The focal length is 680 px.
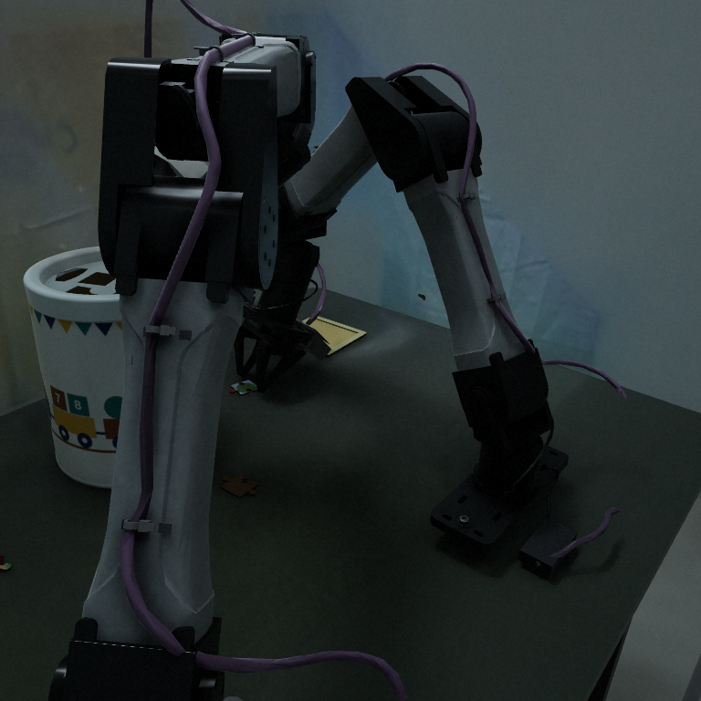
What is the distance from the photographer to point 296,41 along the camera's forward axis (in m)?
0.534

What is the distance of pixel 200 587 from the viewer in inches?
14.78

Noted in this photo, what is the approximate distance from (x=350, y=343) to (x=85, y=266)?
0.449 m

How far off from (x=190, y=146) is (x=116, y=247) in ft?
0.265

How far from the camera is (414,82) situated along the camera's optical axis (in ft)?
2.334

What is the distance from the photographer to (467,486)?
726 millimetres

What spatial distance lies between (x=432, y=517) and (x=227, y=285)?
398 millimetres

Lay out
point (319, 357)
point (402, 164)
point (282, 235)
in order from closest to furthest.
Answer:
point (402, 164), point (282, 235), point (319, 357)

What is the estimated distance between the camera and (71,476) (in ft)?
2.489

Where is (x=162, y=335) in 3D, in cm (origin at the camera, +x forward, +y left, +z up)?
(36.6, 10.2, 0.8)

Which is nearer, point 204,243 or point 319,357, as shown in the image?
point 204,243

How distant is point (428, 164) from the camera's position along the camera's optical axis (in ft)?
2.147

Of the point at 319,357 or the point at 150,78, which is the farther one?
the point at 319,357

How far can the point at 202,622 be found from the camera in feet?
1.220

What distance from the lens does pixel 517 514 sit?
2.258 feet

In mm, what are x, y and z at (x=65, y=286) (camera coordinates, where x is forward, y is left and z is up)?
(723, 304, 69)

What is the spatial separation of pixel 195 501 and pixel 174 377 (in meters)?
0.069
